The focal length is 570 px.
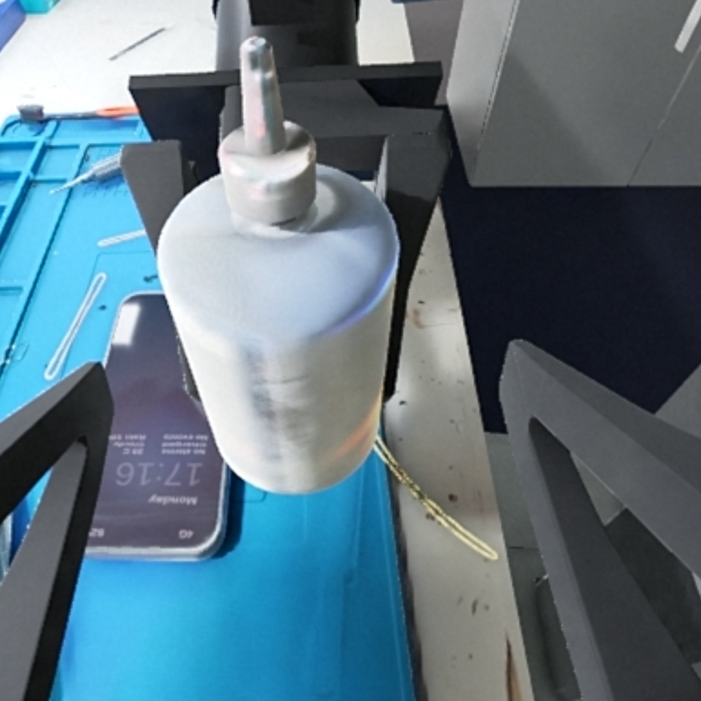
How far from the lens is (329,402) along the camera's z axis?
147mm

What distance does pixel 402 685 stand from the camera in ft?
0.81

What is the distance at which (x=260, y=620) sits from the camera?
25.4cm

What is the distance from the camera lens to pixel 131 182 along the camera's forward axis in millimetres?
159

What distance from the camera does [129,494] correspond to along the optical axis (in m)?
0.27

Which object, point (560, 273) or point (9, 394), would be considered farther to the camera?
point (560, 273)

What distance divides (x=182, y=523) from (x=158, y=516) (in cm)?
1.2

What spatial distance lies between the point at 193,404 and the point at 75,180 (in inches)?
8.64

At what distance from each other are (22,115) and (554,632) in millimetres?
767

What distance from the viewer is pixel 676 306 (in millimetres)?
1364

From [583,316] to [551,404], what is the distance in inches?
52.07

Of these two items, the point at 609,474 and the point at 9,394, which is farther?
the point at 9,394

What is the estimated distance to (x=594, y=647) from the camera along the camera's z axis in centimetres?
9.7

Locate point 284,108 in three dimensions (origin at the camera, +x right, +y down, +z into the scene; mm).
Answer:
(-22, -79, 169)

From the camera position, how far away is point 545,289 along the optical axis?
53.98 inches

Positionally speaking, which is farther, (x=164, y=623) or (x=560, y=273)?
(x=560, y=273)

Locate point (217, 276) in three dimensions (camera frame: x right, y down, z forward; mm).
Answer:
(-30, -17, 119)

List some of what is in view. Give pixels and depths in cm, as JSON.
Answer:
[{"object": "white squeeze bottle", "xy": [291, 414], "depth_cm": 14.7}]
